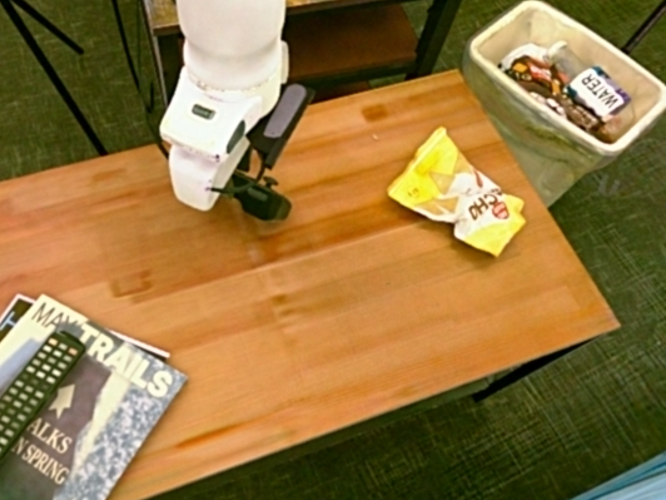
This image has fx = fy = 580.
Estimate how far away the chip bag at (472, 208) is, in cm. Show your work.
True size ~ 16.5 cm
Edges: (413, 159), (509, 239)
Size in pixels = sqrt((509 - 413)**2 + (239 - 159)**2) = 125 px
Depth = focal length * true size / size in pixels = 580 * 16.5 / 125 = 76.6 cm
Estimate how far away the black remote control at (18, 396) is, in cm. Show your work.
True size ~ 4.6 cm
Edges: (7, 387), (39, 413)
Size in pixels = sqrt((39 - 7)**2 + (413 - 387)**2) = 41 px
Depth = focal length * true size / size in pixels = 580 * 4.6 / 41 = 65.1 cm
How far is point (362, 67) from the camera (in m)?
1.03
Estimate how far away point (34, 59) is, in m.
1.50
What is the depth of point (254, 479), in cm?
107.2
